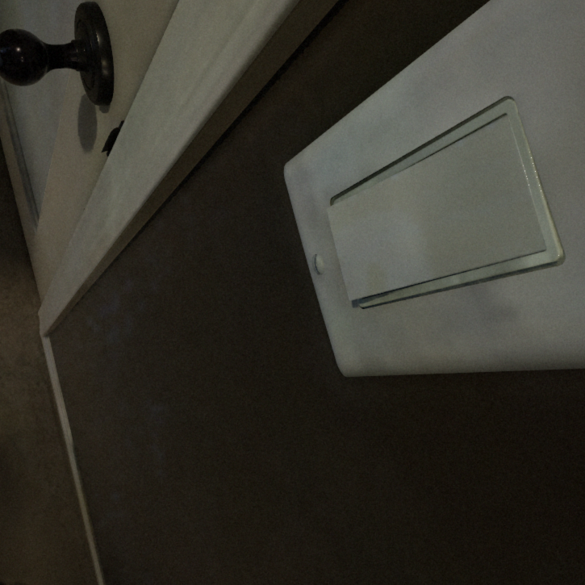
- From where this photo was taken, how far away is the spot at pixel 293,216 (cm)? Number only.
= 19.2
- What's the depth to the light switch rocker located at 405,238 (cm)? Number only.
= 13.5
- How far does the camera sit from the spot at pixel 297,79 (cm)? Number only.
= 17.2
